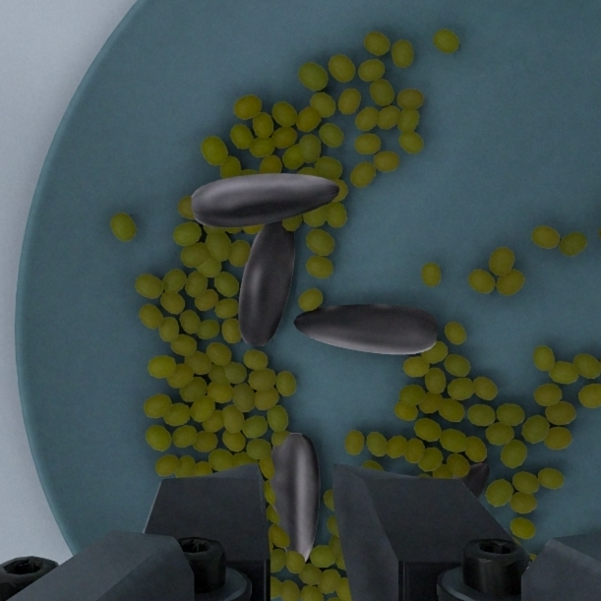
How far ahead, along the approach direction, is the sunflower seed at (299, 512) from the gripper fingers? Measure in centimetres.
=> Approx. 2.8 cm.
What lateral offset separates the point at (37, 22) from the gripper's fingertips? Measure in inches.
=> Just about 1.9 in to the left.
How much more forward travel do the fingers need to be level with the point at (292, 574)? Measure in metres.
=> Around 0.033 m to go.
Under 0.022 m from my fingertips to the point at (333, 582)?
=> no
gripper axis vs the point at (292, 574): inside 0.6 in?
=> no
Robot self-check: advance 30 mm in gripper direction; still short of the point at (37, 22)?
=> no
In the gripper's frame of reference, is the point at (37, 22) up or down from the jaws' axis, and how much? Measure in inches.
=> The up/down move of the end effector in its own frame that lines it up with the point at (37, 22) is 3.4 in up.
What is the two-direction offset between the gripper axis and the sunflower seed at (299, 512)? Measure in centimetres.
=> The gripper should go 0.2 cm to the right and 1.2 cm down.
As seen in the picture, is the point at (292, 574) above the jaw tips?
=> No.
